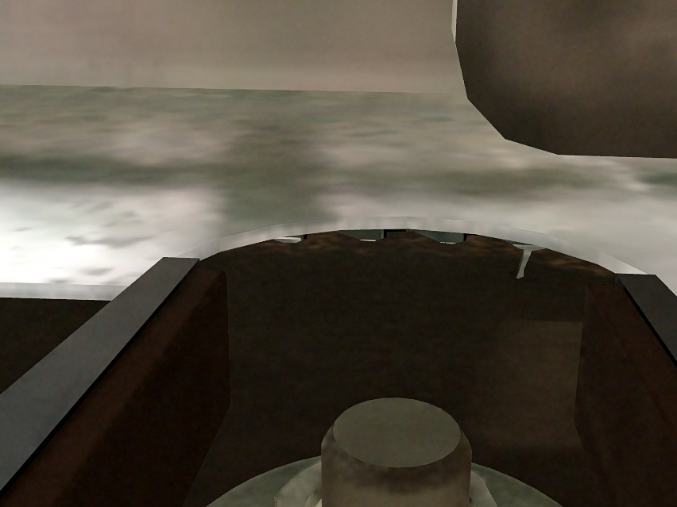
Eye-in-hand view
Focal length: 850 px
Q: What's the straight distance from the spot at x=146, y=350 over to the spot at x=324, y=503? Measure in cm. Roughly is fine.
A: I get 3cm.
Q: What depth would a depth sensor at the camera report for the spot at x=346, y=278? Measure in cm. Roughly is fine.
A: 18cm.
Q: How far is the spot at x=133, y=296 from where the picture was taken? Measure in cm. Roughly is fine.
A: 8cm from the camera.
Q: From this vantage point, how far off is the spot at x=324, y=503? Measure in cm. Roughly is fine.
A: 8cm, roughly.
Q: I'd like the distance from the camera to the spot at x=569, y=332. Measure in cm. Roughly is fine.
A: 16cm from the camera.
